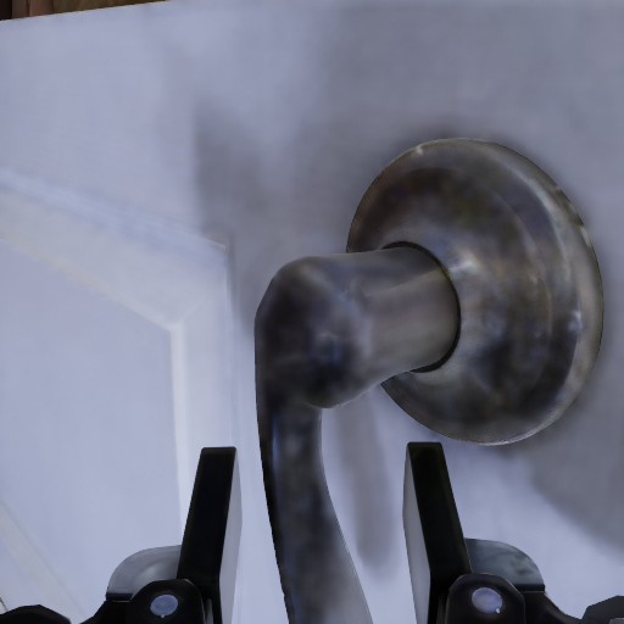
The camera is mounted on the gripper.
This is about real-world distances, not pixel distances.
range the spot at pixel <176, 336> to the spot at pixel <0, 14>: 843 mm
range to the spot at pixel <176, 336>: 283 mm
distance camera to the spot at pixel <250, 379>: 242 mm
